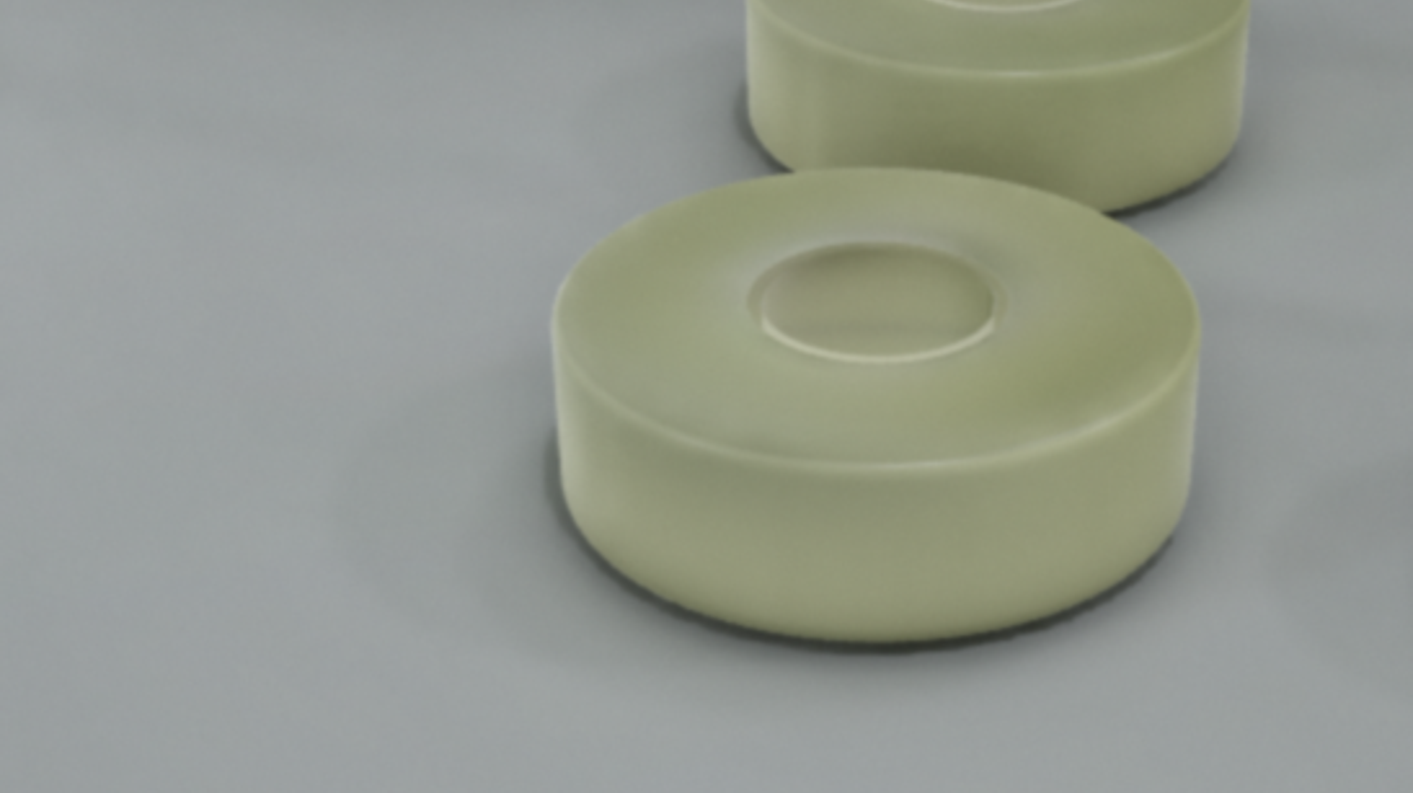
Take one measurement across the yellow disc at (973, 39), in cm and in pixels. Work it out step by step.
Physical size ≈ 5.7 cm
Edge pixels: (746, 10), (1244, 74)
Apparent size = √((1244 - 746)² + (74 - 10)²) = 502 px
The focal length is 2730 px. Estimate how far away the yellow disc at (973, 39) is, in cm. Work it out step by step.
Depth = focal length × physical size / apparent size = 2730 × 5.7 / 502 = 31.0 cm
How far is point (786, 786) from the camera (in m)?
0.22
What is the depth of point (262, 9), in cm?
35.5
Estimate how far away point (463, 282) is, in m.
0.29
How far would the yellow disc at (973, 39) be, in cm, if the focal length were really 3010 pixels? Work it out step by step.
Depth = focal length × physical size / apparent size = 3010 × 5.7 / 502 = 34.2 cm
